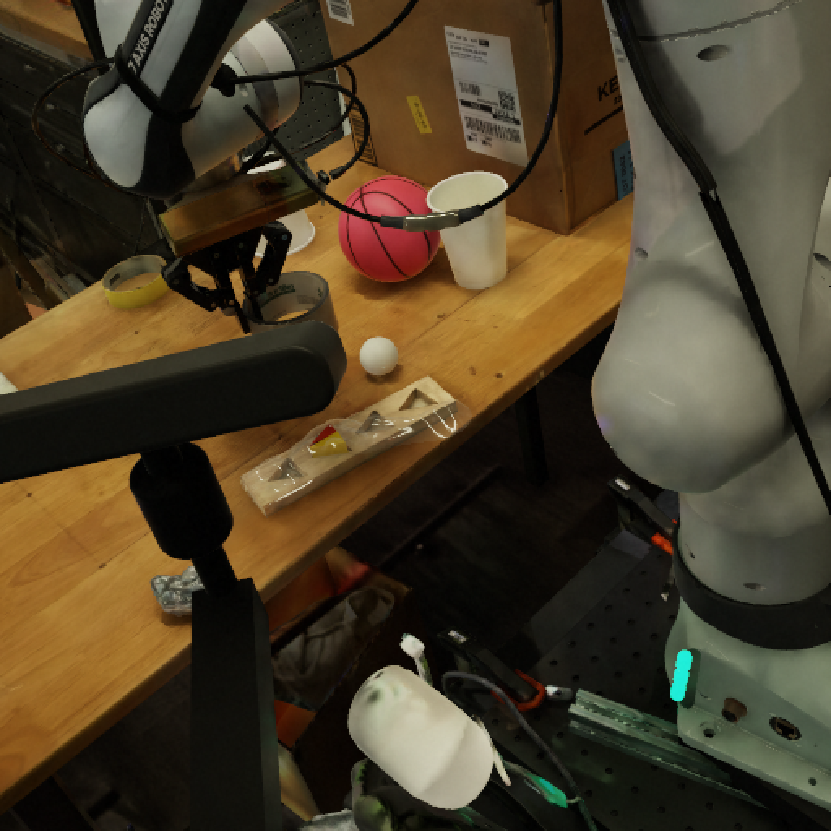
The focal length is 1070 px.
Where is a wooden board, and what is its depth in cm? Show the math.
Location: (430, 404)
Endpoints: (246, 494), (454, 399)
Size in the image = √((454 − 246)² + (494 − 399)²) = 229 px
True size ≈ 21.8 cm
Distance from the camera = focal length × true size / size in the image = 1070 × 21.8 / 229 = 101.9 cm
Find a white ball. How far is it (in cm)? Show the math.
Location: (382, 362)
Endpoints: (360, 356), (397, 356)
Size in the image = 397 − 360 = 37 px
True size ≈ 3.8 cm
Distance from the camera = focal length × true size / size in the image = 1070 × 3.8 / 37 = 109.9 cm
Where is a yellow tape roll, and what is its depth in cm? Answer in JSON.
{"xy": [148, 291], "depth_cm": 130.2}
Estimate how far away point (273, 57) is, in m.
0.83
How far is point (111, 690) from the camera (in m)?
0.87
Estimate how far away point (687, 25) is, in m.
0.49
